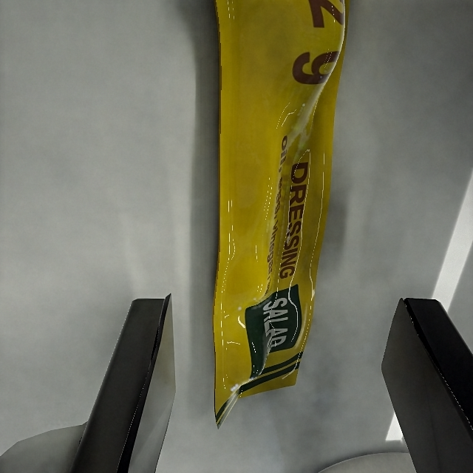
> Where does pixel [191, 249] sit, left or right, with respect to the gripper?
left
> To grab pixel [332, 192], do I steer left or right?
right
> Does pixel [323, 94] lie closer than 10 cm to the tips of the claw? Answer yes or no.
yes
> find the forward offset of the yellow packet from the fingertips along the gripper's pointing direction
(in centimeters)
0.5 cm
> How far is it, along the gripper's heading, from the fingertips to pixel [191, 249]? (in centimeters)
1.5 cm
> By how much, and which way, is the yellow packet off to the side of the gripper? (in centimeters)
left: 0.3 cm
